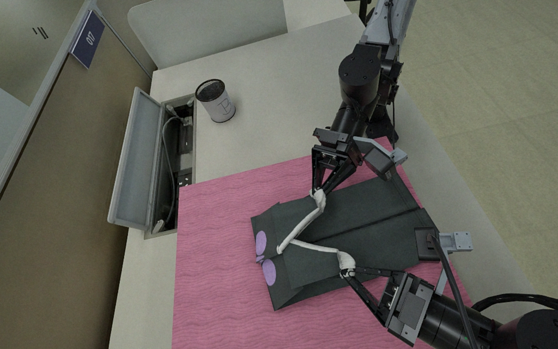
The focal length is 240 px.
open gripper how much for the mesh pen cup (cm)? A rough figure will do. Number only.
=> 8
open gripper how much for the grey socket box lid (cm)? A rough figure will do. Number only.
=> 10
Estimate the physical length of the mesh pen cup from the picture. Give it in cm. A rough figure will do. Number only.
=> 13
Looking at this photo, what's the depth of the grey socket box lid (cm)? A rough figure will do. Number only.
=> 65
